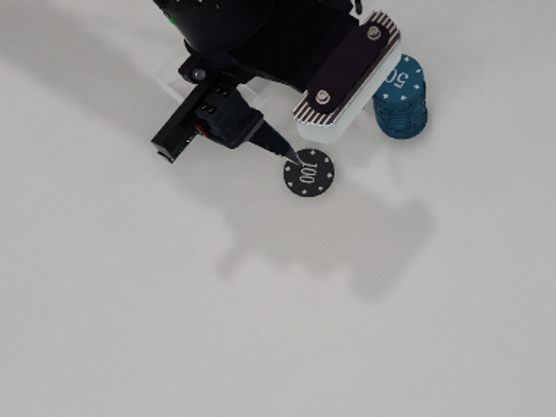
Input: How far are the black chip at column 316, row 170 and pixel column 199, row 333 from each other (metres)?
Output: 0.148 metres.
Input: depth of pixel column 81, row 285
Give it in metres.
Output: 0.622 metres.
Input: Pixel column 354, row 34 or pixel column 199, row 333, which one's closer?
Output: Pixel column 354, row 34.
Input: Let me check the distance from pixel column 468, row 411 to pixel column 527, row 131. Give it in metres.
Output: 0.212 metres.
